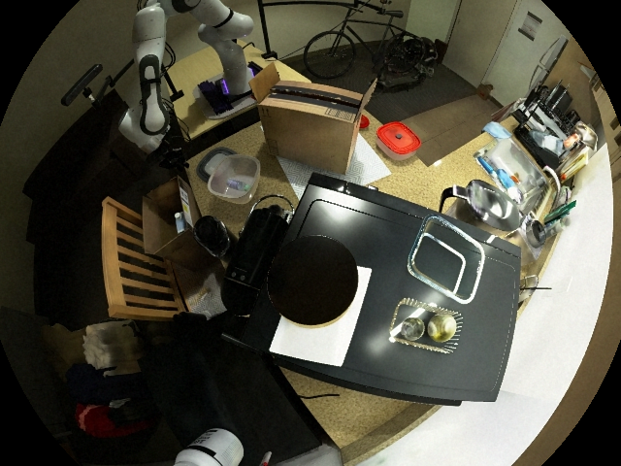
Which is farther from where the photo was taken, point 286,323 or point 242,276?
point 242,276

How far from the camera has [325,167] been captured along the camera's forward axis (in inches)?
30.60

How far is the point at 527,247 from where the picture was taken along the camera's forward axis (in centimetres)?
56.7

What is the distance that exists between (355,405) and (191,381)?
0.52 metres

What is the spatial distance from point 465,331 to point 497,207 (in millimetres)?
349

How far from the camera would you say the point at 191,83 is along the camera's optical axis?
3.535 feet

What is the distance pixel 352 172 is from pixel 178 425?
3.694ft

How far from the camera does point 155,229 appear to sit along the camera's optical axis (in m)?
0.71

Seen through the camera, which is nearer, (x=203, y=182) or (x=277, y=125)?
(x=277, y=125)

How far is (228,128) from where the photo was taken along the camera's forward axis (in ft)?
3.36

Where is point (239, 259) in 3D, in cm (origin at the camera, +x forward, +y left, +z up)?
(44.9, 14.7, -5.5)

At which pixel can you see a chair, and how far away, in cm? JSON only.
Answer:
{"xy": [108, 240], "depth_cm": 55.5}

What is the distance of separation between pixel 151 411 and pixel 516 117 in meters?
2.57

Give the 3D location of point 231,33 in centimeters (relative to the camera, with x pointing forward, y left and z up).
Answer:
(59.9, 30.8, 77.7)

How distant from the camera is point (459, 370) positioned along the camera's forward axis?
0.29 metres

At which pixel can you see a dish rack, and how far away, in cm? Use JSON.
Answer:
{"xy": [525, 118], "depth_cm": 83.3}

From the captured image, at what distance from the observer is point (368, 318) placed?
1.098 feet

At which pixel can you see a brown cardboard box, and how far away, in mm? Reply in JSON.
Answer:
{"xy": [294, 118], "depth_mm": 622}

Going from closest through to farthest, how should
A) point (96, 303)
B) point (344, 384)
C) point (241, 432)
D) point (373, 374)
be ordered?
1. point (373, 374)
2. point (344, 384)
3. point (241, 432)
4. point (96, 303)

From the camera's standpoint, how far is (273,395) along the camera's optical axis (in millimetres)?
546
